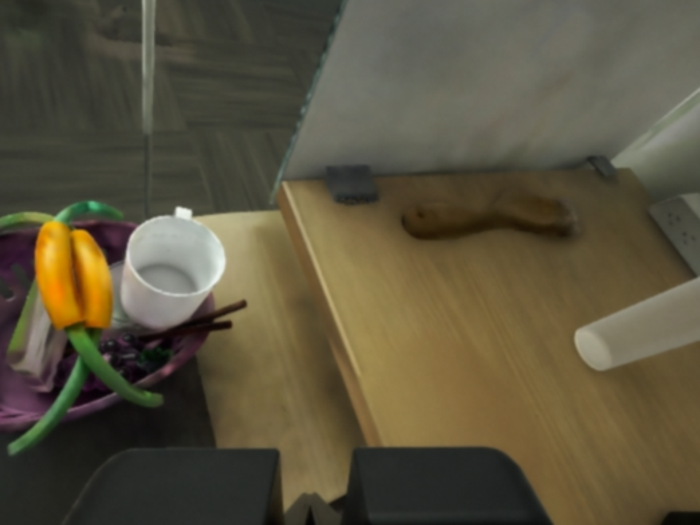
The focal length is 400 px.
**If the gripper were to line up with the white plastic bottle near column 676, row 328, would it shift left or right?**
right

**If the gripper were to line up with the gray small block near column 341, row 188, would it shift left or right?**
right

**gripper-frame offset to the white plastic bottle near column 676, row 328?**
right: 13.2 inches, down: 2.2 inches and forward: 8.1 inches

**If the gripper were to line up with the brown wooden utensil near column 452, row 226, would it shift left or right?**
right

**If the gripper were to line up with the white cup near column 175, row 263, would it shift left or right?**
left

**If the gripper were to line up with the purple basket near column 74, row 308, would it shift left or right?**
left

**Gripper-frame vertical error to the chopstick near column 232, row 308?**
down: 1.1 inches

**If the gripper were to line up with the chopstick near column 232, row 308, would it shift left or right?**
left

